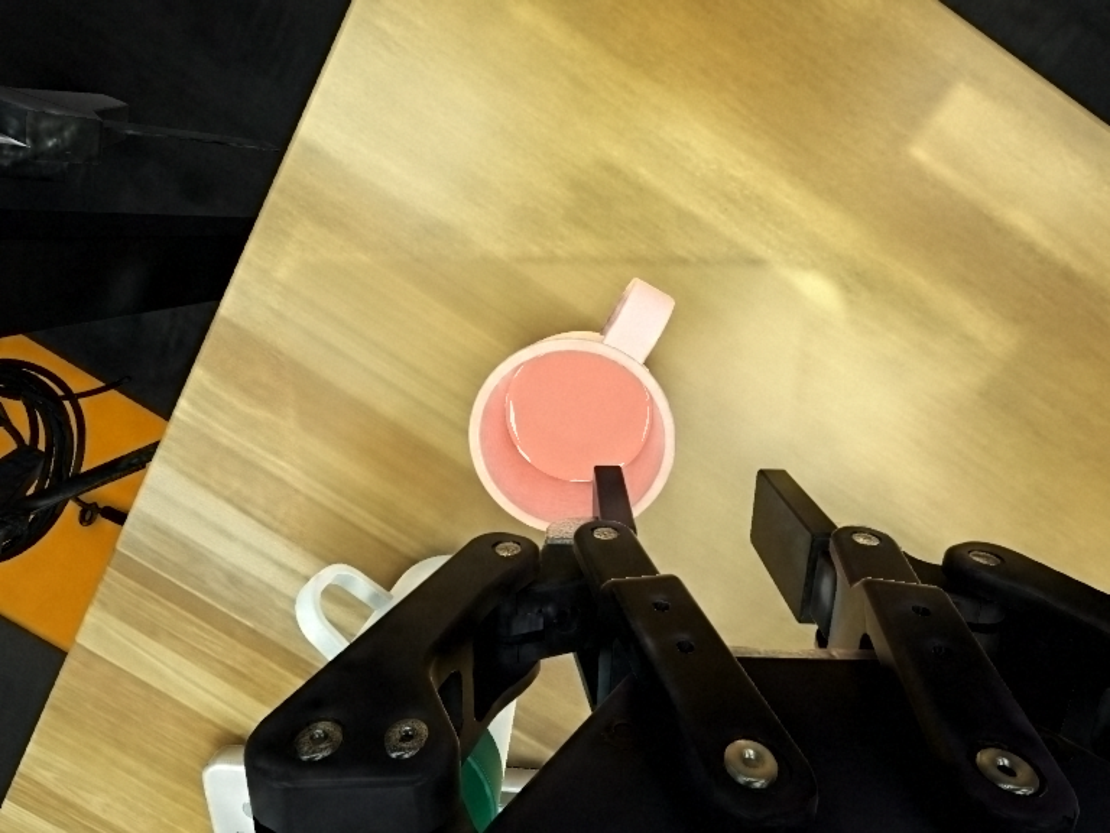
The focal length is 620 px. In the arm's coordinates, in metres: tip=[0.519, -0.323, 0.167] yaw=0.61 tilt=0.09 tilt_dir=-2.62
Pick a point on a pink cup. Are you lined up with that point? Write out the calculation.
Pink cup: pixel (580, 411)
Spot straight below the gripper: (665, 407)
Error right in the image ≈ -0.033 m
Error up in the image ≈ 0.007 m
Image right, in the arm's axes = (cos(yaw), sin(yaw)) = (cos(0.61), sin(0.61)) = (0.820, 0.573)
Image up, in the arm's axes = (-sin(yaw), cos(yaw)) = (-0.573, 0.820)
Move = error right · image right + error up · image up = -0.033 · (0.820, 0.573) + 0.007 · (-0.573, 0.820) = (-0.031, -0.013) m
New position = tip + move = (0.519, -0.323) + (-0.031, -0.013) = (0.488, -0.336) m
Distance to move = √((-0.031)² + (-0.013)²) = 0.034 m
Lined up (within 0.02 m)? 0.034 ≥ 0.02, so no
